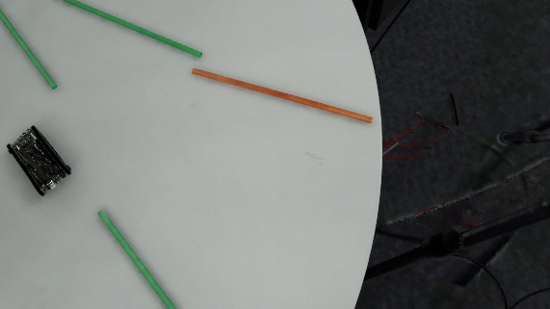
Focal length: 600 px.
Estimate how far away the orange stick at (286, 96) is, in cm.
78.9
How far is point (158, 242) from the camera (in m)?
0.712
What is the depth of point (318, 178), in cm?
73.5
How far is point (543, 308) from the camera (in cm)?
132.9
